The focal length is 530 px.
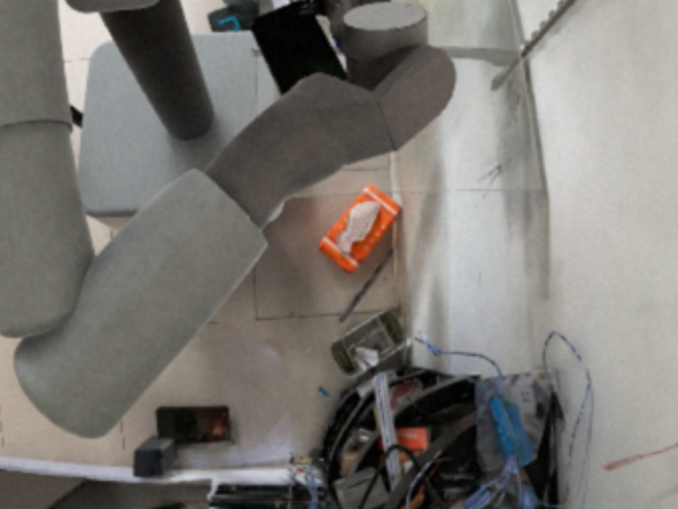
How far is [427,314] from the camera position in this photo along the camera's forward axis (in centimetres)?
123.4

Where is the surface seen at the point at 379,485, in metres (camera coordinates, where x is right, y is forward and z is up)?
(0.059, 0.809, -0.376)

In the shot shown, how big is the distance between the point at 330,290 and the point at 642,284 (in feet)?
3.483

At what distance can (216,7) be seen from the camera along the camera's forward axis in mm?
1542

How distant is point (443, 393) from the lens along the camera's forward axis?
35.98 inches

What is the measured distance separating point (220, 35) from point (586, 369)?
3.797 ft

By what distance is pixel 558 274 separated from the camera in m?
0.628

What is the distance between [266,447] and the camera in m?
1.402

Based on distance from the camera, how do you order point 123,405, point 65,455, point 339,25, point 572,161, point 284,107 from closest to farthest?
point 123,405 < point 284,107 < point 339,25 < point 572,161 < point 65,455

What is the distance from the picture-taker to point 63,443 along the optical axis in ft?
4.416

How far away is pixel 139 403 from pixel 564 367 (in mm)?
1169

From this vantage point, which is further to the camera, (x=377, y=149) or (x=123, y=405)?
(x=377, y=149)

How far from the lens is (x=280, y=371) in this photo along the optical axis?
1432 mm

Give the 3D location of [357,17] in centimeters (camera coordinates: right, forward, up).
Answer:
(1.1, 37.8, 18.1)

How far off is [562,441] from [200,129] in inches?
39.19

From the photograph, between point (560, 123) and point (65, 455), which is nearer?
point (560, 123)

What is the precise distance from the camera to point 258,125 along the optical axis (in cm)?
35.7
